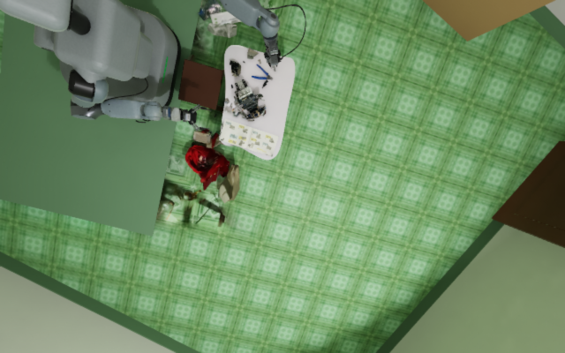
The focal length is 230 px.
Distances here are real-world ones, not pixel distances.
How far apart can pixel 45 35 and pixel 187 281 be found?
1825 mm

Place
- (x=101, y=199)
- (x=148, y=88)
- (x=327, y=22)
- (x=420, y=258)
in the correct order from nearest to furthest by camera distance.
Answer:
(x=148, y=88)
(x=327, y=22)
(x=101, y=199)
(x=420, y=258)

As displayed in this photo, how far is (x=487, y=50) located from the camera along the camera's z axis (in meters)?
1.679

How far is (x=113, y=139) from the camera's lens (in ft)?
5.475

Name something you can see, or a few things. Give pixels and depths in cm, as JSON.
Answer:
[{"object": "brown stool", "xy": [199, 82], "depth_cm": 147.5}, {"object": "red bag", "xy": [212, 162], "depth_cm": 165.3}, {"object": "open instruction booklet", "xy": [249, 140], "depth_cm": 145.7}]

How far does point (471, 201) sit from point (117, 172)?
2868 mm

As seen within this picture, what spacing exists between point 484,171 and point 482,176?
0.038 metres

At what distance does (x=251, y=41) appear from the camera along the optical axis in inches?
62.66

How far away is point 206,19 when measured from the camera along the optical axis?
1.546 meters

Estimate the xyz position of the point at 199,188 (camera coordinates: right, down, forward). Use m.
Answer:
(-0.656, 0.094, 1.775)

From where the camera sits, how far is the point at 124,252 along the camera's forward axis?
1848mm

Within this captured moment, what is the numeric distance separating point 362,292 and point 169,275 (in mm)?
1692

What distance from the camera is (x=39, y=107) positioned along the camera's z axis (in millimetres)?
1603

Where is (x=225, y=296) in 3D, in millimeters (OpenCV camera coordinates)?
(-497, 1052, 1970)

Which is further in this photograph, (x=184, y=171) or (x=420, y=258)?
(x=420, y=258)

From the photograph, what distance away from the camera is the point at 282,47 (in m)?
1.609

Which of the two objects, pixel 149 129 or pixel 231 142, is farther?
pixel 149 129

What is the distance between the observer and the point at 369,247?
1.943 meters
